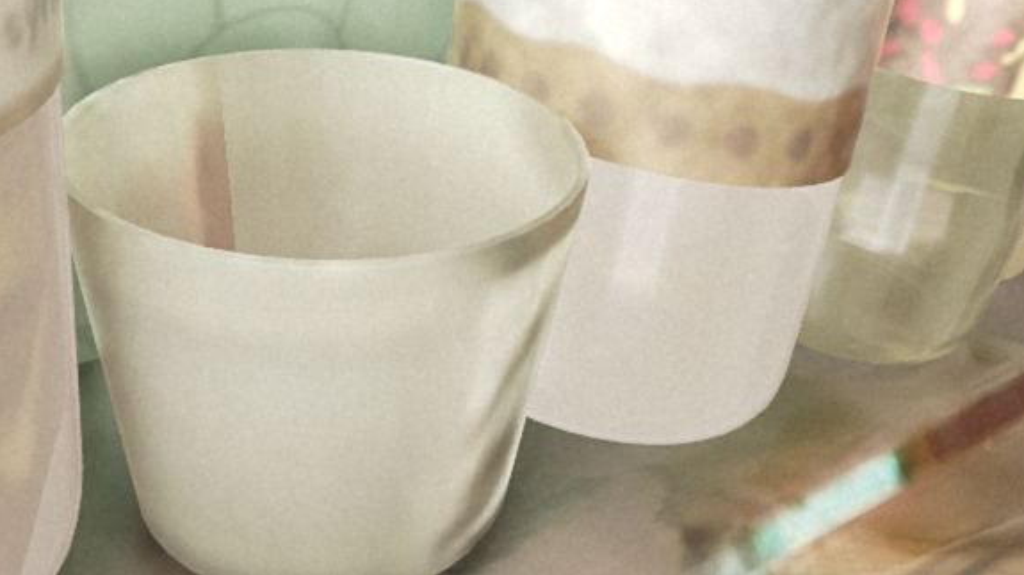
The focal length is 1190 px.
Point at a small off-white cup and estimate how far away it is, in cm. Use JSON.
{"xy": [227, 234], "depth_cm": 21.3}
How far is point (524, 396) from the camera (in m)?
0.184
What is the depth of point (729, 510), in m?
0.223
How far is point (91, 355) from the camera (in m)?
0.224
